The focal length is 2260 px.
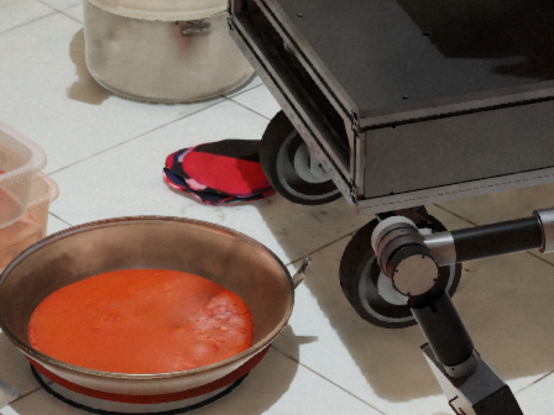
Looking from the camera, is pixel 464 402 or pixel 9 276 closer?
pixel 464 402

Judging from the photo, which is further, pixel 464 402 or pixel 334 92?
pixel 334 92

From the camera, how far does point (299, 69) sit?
2.91m

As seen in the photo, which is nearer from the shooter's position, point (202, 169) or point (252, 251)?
point (252, 251)

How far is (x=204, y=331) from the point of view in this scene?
278.8cm

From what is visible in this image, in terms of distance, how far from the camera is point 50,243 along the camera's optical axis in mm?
2878

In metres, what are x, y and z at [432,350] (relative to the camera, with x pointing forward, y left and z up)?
(2.422, -0.166, -0.153)

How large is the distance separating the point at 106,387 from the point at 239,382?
0.18m

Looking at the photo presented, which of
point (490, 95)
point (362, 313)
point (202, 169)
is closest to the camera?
point (490, 95)

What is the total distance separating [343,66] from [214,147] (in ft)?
2.00

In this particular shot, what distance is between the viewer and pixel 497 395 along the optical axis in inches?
90.83

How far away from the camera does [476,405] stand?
7.564 feet

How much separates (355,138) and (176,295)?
0.39 metres

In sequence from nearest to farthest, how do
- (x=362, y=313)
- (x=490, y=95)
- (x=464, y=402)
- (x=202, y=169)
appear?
1. (x=464, y=402)
2. (x=490, y=95)
3. (x=362, y=313)
4. (x=202, y=169)

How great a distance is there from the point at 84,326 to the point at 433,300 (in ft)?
2.06

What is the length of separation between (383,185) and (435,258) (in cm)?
28.6

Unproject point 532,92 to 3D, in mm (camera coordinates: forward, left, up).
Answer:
(2611, -295, 134)

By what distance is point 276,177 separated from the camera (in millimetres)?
3026

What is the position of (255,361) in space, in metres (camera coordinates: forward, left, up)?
(2.735, 0.026, -0.186)

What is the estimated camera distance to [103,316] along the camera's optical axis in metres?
2.81

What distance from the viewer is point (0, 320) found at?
270.4cm

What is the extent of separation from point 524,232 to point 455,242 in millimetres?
74

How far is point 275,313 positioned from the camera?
9.126 feet
